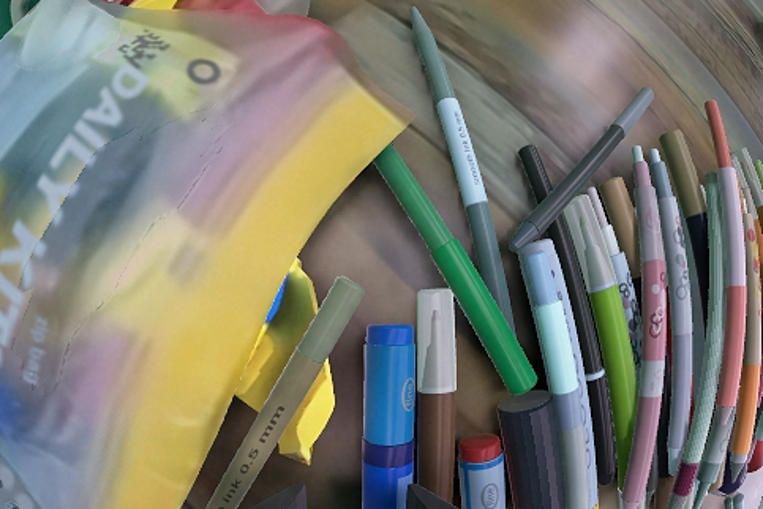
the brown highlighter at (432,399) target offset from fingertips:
Right: 2.3 cm, up: 3.0 cm, forward: 1.2 cm.
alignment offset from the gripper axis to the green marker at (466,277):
Right: 3.4 cm, up: 6.8 cm.
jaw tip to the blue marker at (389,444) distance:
2.1 cm.
